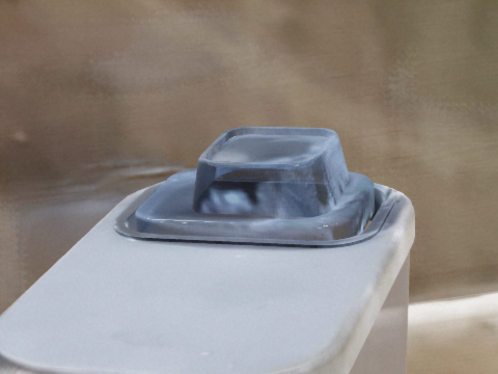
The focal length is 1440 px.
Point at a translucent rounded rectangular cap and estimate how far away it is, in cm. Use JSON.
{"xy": [308, 186], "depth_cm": 41.9}
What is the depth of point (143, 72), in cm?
51.9
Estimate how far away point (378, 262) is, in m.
0.399
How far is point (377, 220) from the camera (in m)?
0.426
